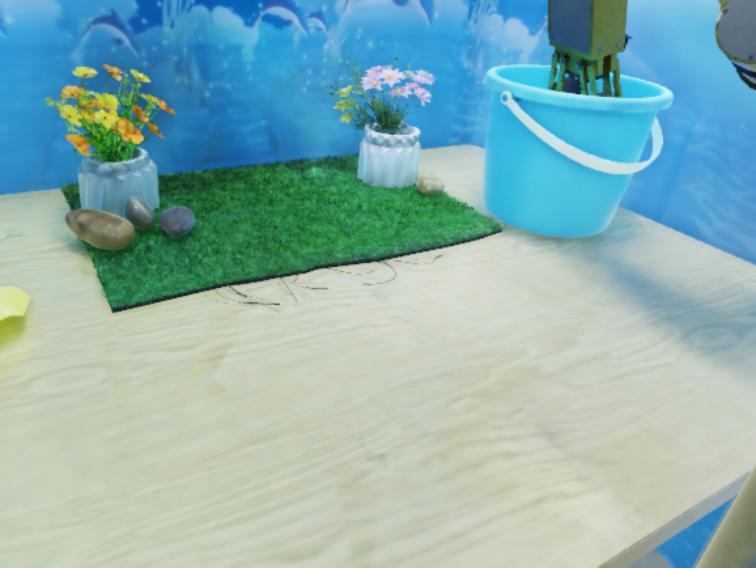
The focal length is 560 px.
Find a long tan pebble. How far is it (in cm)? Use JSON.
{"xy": [84, 221], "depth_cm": 58.2}
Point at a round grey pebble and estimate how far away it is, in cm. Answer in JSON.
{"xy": [143, 216], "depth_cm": 62.2}
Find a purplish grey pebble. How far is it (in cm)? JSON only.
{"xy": [171, 223], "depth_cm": 61.7}
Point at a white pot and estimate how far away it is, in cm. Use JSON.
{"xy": [134, 172], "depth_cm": 65.0}
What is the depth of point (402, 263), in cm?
61.7
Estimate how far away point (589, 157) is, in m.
0.62
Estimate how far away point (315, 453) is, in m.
0.37
